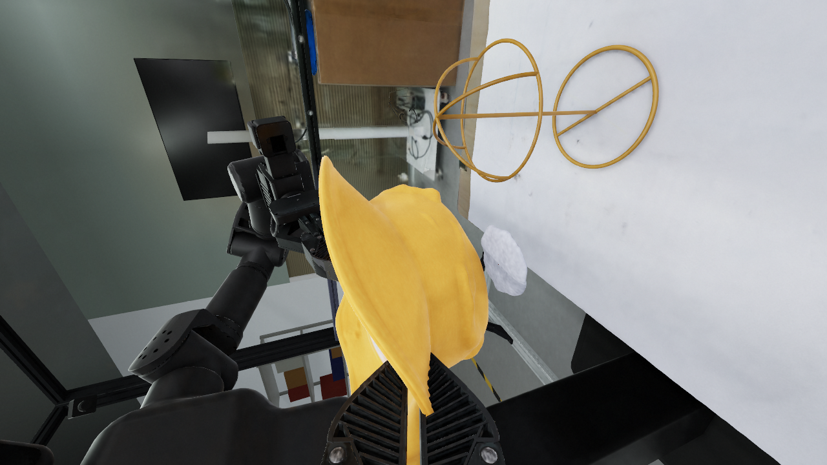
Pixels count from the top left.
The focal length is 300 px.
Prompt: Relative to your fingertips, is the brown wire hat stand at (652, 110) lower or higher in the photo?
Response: Higher.

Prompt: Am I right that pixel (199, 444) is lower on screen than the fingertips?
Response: Yes.

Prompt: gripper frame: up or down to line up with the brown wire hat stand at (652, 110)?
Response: Up.

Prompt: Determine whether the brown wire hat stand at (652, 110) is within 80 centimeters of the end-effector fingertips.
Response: Yes.

